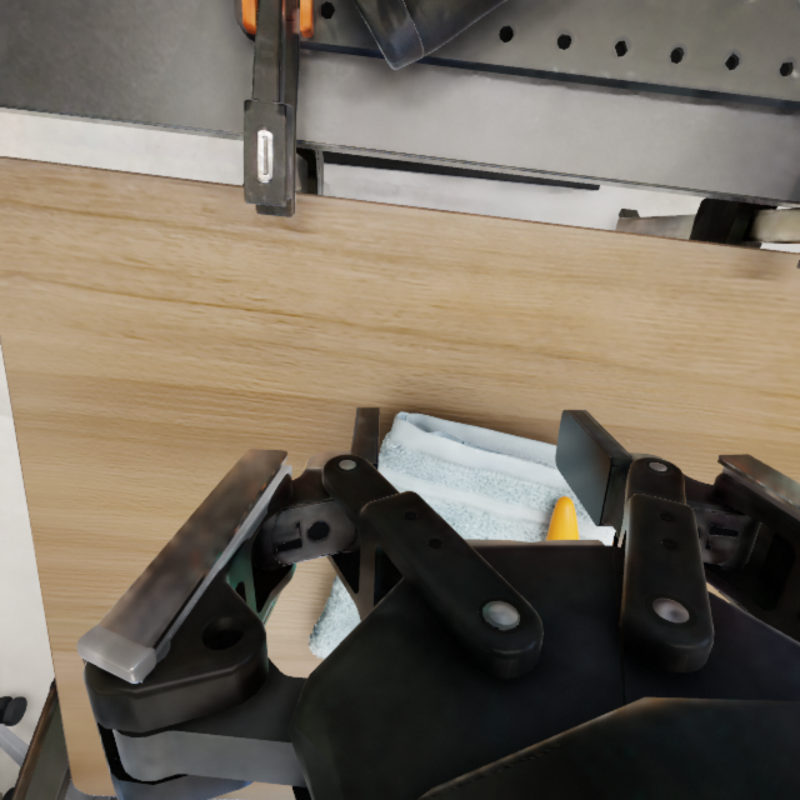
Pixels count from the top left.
Question: Compute the up-down displacement of the orange toy carrot from the gripper's pointing axis in the gripper's frame. Give it in cm.
Answer: Target offset 9.4 centimetres down.

Question: depth from camera for the orange toy carrot
Give it in cm.
Answer: 28.2 centimetres or so.

Question: How far to the left or right of where the gripper is pointing is the orange toy carrot, in cm?
Answer: Maybe 7.4 centimetres to the right.

Question: how far do I still have to push forward to be even with the spot at (796, 208)
Give it in cm.
Answer: 11.2 centimetres from the fingertips.

Question: Lining up with the spot at (245, 69) — what's the left/right and up/down move for the gripper, in cm?
Answer: It needs 8.8 centimetres to the left and 12.7 centimetres up.

Question: Ignoring left-right and up-down, how far ahead of the fingers along the gripper's pointing direction is the spot at (245, 69), in cm?
Answer: Around 10.8 centimetres forward.

